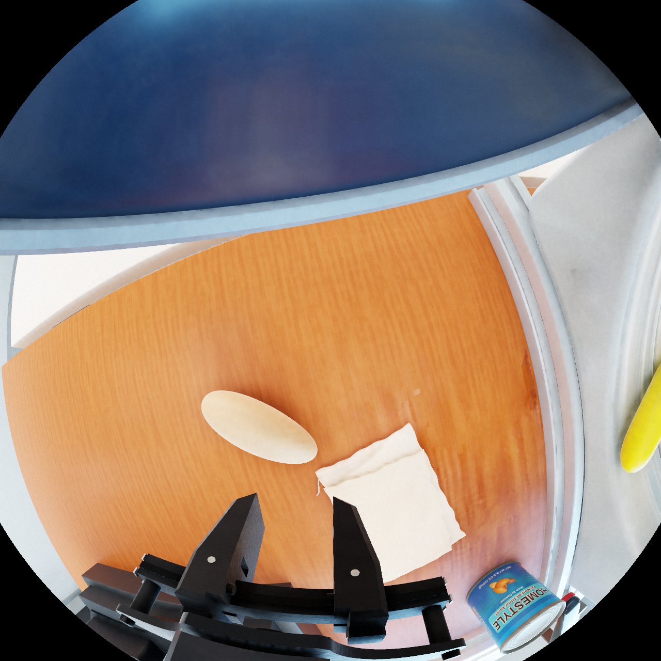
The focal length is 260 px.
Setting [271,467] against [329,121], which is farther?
[271,467]

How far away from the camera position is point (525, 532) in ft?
0.48

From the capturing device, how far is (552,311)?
13.5 cm

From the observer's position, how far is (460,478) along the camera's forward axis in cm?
15.4

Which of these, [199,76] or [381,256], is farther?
[381,256]

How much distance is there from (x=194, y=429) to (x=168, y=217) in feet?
0.47

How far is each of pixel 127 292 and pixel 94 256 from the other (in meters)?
0.09

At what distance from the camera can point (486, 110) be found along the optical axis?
0.183 feet

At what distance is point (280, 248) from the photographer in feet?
0.57

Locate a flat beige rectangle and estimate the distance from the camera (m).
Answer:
[425,516], 0.145 m

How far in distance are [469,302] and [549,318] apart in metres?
0.06

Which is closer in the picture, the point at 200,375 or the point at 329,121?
the point at 329,121

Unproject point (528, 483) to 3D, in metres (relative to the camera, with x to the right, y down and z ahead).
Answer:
(0.169, 0.131, 0.153)

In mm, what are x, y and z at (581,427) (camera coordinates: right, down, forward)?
(187, 73, 123)

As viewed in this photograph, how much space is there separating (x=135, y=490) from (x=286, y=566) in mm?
133

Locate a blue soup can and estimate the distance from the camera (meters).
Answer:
(484, 585), 0.126 meters

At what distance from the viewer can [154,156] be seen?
46mm

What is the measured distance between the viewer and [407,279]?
0.17m

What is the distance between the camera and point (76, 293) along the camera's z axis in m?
0.18
